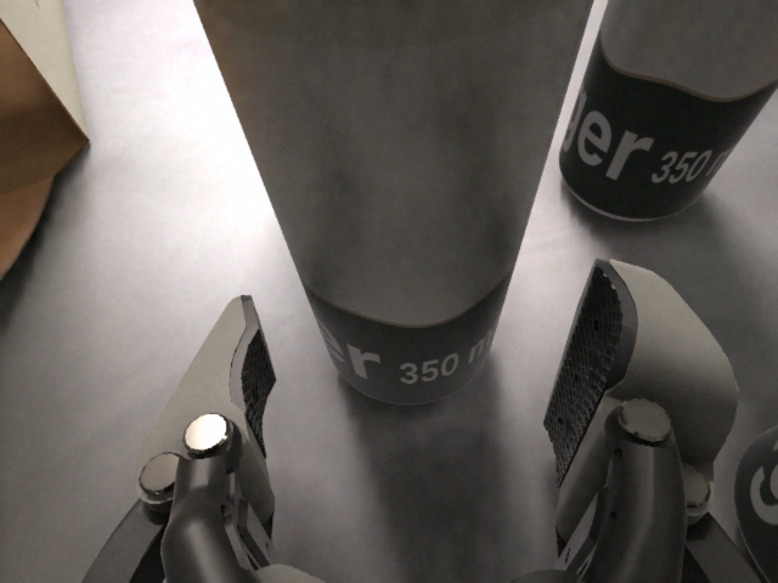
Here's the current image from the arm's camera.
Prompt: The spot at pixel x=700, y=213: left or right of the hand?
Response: right

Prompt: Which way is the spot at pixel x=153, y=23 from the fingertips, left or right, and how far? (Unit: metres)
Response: left by 0.159

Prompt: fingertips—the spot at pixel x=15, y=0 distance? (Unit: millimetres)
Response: 229

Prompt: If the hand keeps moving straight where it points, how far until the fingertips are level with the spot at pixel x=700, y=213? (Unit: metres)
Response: 0.067

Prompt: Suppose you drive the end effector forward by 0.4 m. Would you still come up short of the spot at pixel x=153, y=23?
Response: No.

